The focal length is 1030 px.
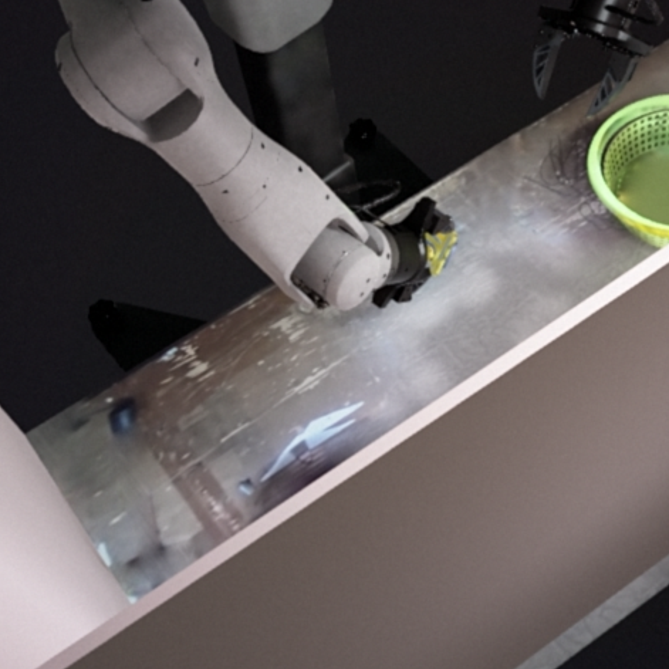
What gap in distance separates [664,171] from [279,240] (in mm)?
665

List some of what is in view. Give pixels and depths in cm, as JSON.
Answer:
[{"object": "green basket", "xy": [654, 191], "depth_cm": 142.4}]

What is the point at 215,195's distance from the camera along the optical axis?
99.2 centimetres

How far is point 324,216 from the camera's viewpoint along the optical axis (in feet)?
3.46

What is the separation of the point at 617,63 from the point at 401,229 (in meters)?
0.34

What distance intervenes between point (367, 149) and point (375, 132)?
47mm

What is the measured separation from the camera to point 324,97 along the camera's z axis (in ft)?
5.01

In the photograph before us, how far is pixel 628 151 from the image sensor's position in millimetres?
1442

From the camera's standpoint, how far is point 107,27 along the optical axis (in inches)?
34.79

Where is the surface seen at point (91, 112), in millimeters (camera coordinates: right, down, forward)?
(-214, -195, 910)

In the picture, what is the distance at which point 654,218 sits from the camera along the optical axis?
4.595 ft

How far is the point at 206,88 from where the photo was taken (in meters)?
0.92

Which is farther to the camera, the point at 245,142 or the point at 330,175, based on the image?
the point at 330,175

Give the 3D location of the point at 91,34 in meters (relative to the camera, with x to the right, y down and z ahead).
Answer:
(-0.209, -0.258, 0.889)

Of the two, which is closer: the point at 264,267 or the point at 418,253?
the point at 264,267

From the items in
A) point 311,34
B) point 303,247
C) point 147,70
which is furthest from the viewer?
point 311,34

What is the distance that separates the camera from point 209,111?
3.063ft

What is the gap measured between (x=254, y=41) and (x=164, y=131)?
45.6 cm
